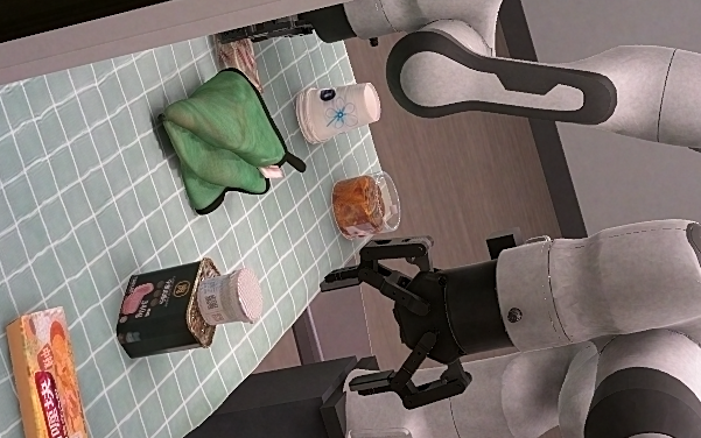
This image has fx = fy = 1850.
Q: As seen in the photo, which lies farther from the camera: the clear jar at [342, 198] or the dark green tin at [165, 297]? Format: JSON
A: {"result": "clear jar"}
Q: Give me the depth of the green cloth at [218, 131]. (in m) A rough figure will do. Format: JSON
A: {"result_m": 2.0}
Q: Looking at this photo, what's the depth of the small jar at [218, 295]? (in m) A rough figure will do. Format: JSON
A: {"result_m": 1.9}
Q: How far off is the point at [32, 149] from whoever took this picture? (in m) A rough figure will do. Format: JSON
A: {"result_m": 1.8}
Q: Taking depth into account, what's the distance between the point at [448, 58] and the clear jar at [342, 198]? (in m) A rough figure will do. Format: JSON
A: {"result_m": 0.4}
